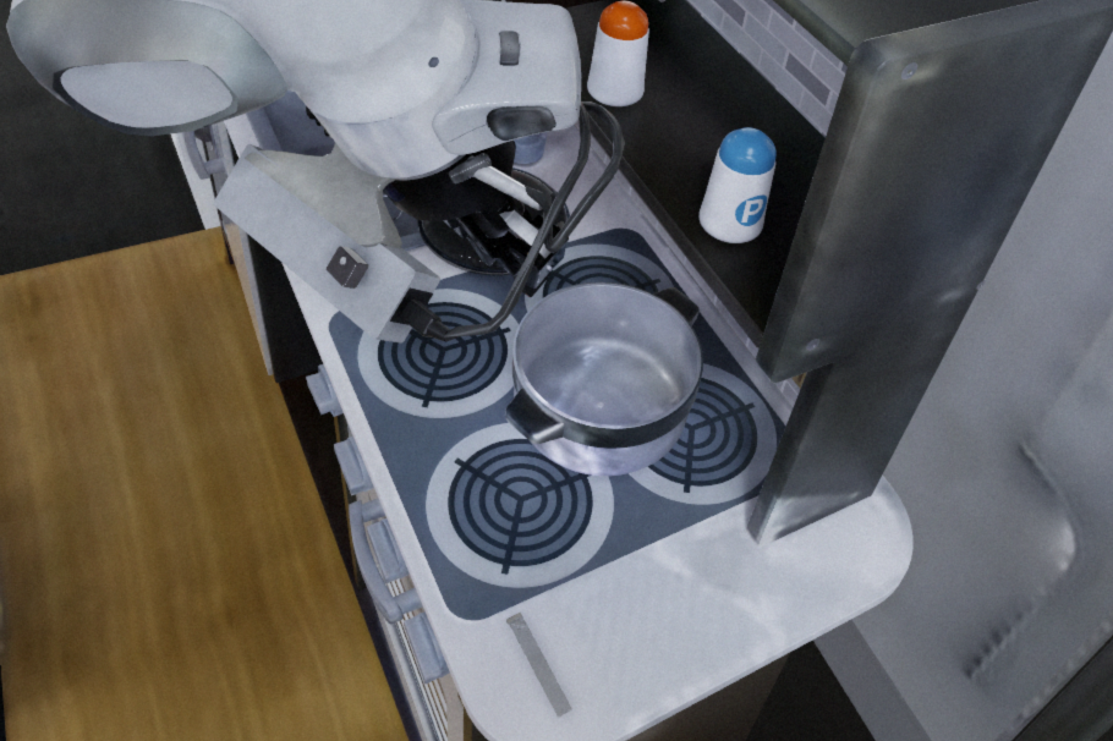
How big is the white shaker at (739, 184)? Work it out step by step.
Actual size ~ 6.2 cm
Opposite edges: (725, 242), (754, 128)
Apparent size = sqrt((754 - 725)**2 + (242 - 128)**2) = 118 px
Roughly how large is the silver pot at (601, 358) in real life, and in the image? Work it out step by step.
Actual size ~ 13.2 cm
Opposite edges: (596, 475), (613, 282)
Apparent size = sqrt((613 - 596)**2 + (475 - 282)**2) = 194 px
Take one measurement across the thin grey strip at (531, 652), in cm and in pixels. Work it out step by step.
Actual size ~ 6.1 cm
Opposite edges: (513, 616), (565, 715)
Apparent size = sqrt((565 - 513)**2 + (715 - 616)**2) = 112 px
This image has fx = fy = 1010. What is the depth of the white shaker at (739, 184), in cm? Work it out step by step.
Depth = focal length * actual size / apparent size = 1010 * 6.2 / 118 = 53.1 cm
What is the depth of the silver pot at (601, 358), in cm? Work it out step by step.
Depth = focal length * actual size / apparent size = 1010 * 13.2 / 194 = 68.7 cm
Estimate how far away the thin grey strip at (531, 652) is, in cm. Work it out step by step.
Depth = focal length * actual size / apparent size = 1010 * 6.1 / 112 = 55.0 cm
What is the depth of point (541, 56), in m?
0.479
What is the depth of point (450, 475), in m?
0.643
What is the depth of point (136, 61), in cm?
39.4
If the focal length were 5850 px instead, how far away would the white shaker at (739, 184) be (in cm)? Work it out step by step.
Depth = focal length * actual size / apparent size = 5850 * 6.2 / 118 = 307.4 cm
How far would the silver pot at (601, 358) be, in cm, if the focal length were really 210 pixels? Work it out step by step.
Depth = focal length * actual size / apparent size = 210 * 13.2 / 194 = 14.3 cm
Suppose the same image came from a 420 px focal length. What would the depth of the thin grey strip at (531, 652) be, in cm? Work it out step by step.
Depth = focal length * actual size / apparent size = 420 * 6.1 / 112 = 22.9 cm
